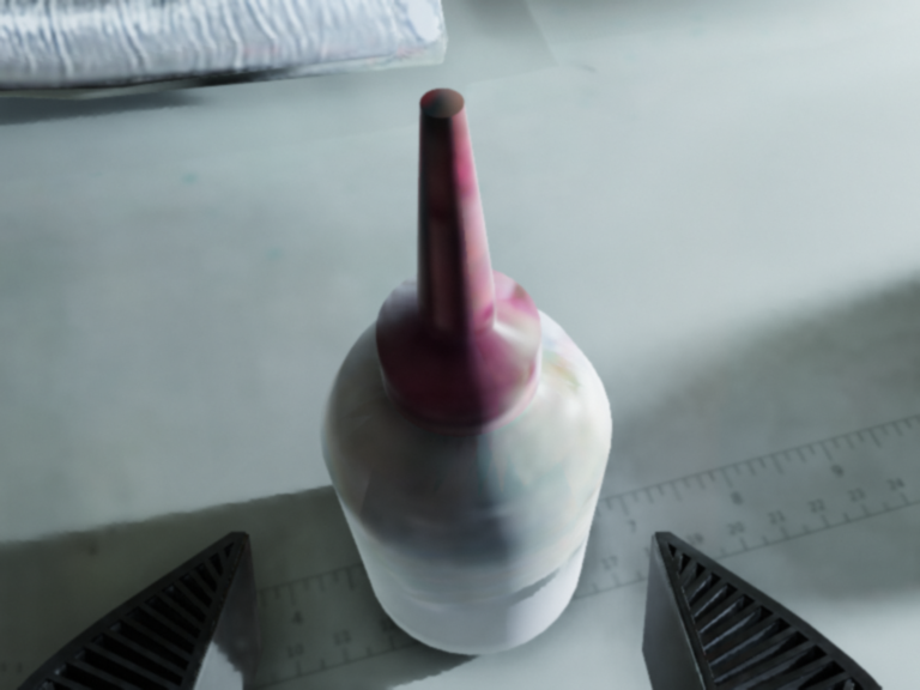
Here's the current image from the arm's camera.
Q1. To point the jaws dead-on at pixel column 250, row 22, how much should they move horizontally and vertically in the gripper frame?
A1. 5.6 cm to the left / 8.9 cm up

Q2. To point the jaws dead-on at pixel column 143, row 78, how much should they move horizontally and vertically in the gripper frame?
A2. 8.5 cm to the left / 7.5 cm up

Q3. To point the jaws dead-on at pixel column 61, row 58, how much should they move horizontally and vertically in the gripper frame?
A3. 10.4 cm to the left / 8.1 cm up

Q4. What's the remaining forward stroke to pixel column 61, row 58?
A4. 11.0 cm

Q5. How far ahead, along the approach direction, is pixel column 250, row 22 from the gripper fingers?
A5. 12.3 cm

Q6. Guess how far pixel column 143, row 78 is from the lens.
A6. 25.6 cm

